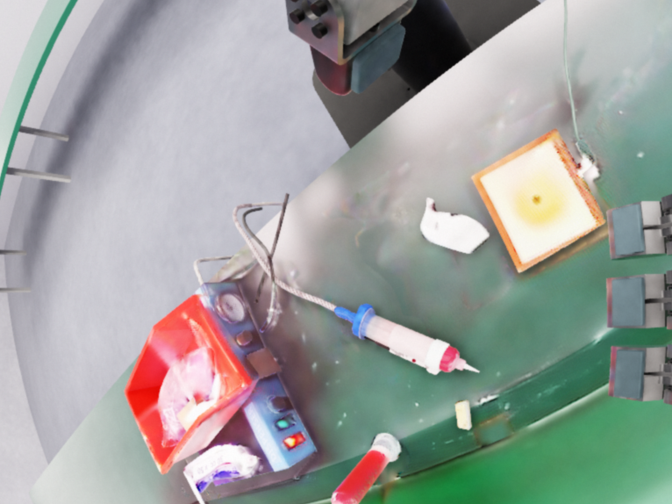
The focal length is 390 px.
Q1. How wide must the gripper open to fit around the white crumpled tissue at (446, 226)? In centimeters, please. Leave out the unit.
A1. 3.6

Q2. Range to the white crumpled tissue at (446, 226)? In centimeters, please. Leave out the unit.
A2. 38.6

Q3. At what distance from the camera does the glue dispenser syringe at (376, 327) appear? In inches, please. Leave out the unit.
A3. 15.8

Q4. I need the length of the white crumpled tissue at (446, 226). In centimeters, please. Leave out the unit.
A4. 6.8

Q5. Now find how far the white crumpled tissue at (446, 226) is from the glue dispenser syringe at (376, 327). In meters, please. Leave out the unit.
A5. 0.127

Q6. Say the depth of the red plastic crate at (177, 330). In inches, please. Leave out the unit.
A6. 17.1

